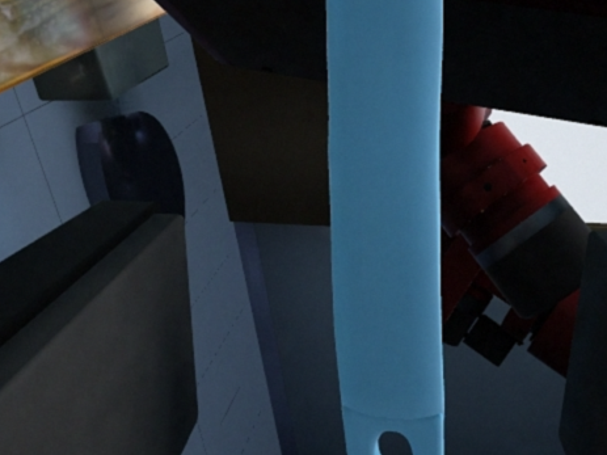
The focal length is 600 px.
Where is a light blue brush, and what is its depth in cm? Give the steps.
Pixel: (404, 324)
Edges: (330, 199), (440, 199)
Size in the image = 440 - 330 = 110 px
True size ~ 1.4 cm
Distance from the camera = focal length * true size / size in the image = 600 * 1.4 / 110 = 7.6 cm
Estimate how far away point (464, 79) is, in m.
0.177
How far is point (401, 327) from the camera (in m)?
0.083
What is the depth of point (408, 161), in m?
0.073
